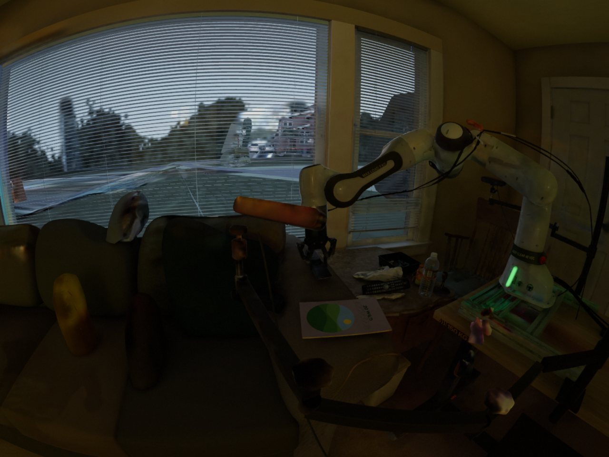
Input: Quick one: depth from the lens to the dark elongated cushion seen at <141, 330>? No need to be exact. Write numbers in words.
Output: sixty-six centimetres
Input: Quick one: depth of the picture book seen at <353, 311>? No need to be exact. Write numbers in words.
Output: sixty-nine centimetres
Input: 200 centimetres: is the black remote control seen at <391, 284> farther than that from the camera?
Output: nope
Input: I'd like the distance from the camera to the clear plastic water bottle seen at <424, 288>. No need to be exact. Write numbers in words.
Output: one hundred one centimetres
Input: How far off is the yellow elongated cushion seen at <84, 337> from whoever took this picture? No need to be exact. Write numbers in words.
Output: sixty-five centimetres
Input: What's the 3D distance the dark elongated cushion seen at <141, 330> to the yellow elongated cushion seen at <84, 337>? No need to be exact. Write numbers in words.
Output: twenty-nine centimetres
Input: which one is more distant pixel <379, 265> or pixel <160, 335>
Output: pixel <379, 265>
